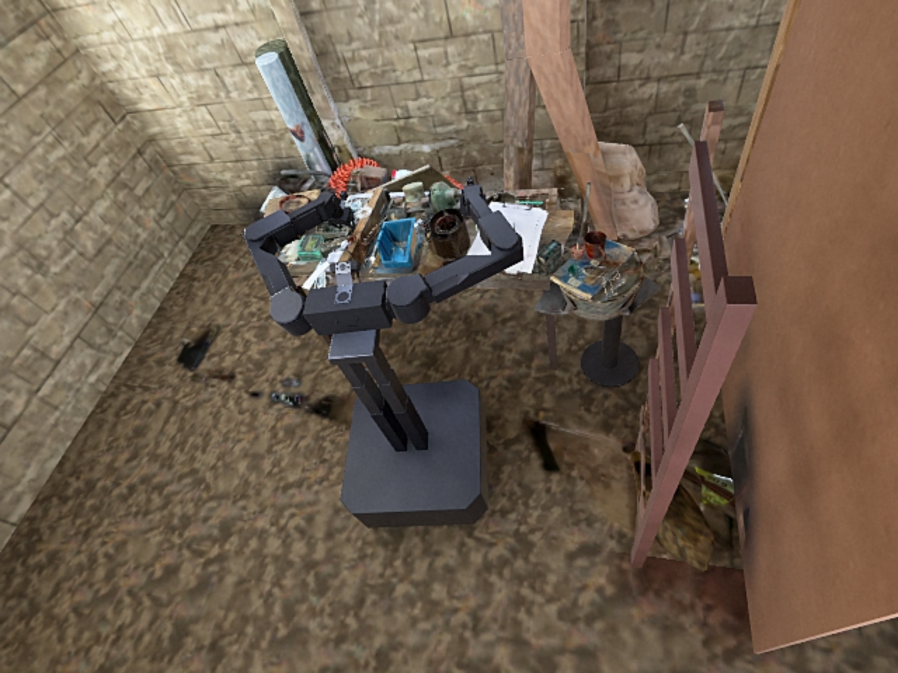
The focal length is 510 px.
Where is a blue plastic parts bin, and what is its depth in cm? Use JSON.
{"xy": [389, 233], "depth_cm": 225.3}
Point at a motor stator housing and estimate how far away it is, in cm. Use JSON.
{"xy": [451, 234], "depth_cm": 205.0}
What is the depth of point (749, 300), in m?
0.70
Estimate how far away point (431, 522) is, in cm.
218.0
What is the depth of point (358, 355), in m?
1.62
